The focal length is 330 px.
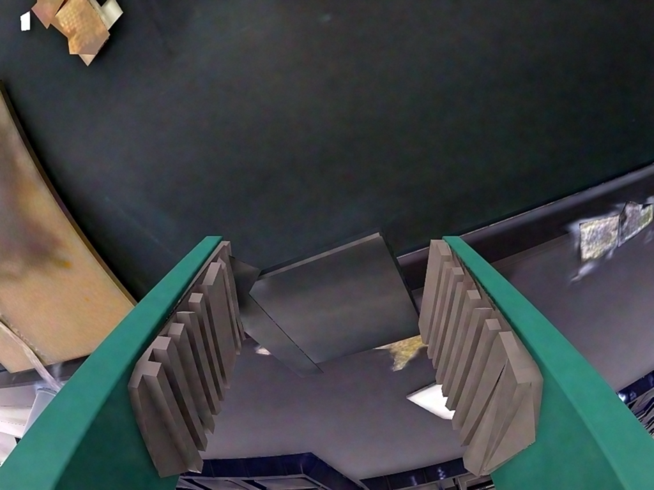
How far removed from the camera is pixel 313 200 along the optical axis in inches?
4.80

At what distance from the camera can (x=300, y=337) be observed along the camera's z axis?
3.48 inches

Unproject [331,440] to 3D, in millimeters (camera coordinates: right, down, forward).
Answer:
(3, 122, 184)

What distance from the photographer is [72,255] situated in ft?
0.393

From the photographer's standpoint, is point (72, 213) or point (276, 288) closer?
point (276, 288)

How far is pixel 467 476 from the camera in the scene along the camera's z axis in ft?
0.749

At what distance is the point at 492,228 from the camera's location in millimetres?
123

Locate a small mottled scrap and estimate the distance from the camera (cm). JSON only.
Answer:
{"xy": [638, 214], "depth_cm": 9.2}

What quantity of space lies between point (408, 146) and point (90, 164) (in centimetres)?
12.5

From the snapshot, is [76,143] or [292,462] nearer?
[76,143]

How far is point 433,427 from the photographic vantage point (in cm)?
18.0

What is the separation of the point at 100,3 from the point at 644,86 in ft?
0.723

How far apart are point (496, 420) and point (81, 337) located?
0.651 ft

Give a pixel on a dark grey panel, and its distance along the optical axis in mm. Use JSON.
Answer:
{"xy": [374, 311], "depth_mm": 81}

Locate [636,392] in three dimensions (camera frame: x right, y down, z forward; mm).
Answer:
(271, 129, 181)

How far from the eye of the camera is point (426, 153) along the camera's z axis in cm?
11.2

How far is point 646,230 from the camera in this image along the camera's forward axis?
0.099m

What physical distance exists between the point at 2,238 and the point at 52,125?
75 mm

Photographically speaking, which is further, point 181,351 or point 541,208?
point 541,208
